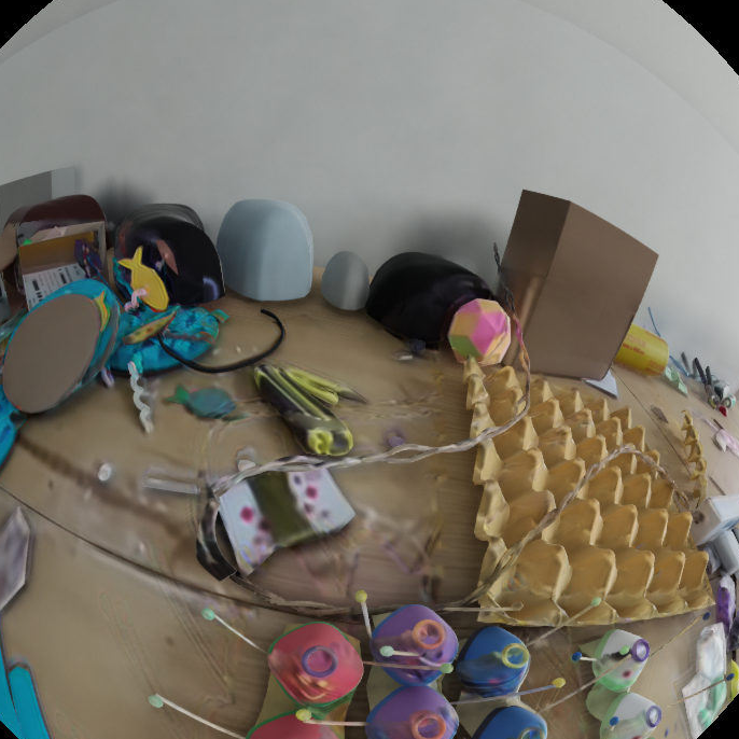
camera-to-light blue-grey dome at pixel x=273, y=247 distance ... 44.3 centimeters.
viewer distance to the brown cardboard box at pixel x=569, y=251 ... 37.2 centimeters.
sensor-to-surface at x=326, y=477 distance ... 23.8 centimeters.
